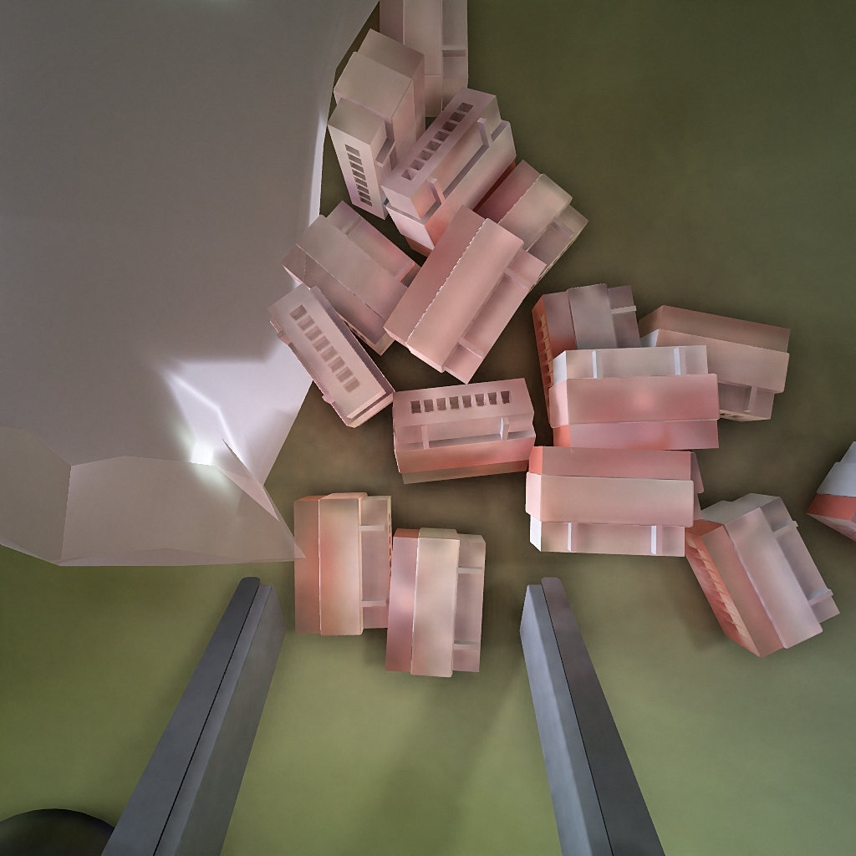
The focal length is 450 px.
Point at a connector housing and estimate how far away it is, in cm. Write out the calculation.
Pixel: (448, 572)
Edge pixels: (389, 599), (482, 605)
Span in the image = √((482 - 389)² + (605 - 599)²) = 93 px
Physical span ≈ 2.1 cm
Depth = focal length · physical span / span in the image = 450 · 2.1 / 93 = 10.2 cm
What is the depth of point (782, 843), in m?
0.11
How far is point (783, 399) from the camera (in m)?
0.12
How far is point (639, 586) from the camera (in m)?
0.12
